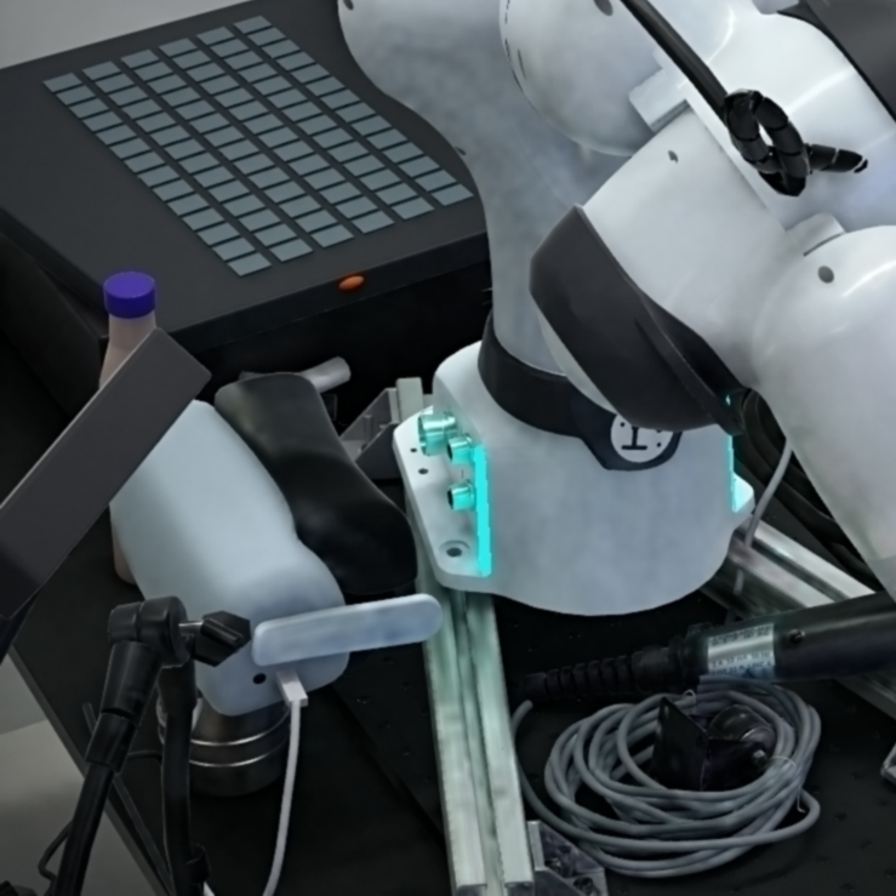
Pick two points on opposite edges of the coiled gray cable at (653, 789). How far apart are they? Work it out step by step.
True size ≈ 15.0 cm
Edges: (550, 824), (820, 733)
Size in the image = √((820 − 550)² + (824 − 733)²) = 285 px
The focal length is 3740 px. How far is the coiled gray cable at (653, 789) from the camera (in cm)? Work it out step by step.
Distance from the camera = focal length × true size / size in the image = 3740 × 15.0 / 285 = 196.8 cm
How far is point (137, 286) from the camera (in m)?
2.030
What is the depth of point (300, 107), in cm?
234.5
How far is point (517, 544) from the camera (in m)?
1.982
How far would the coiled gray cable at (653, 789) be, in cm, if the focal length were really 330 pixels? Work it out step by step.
Distance from the camera = focal length × true size / size in the image = 330 × 15.0 / 285 = 17.4 cm
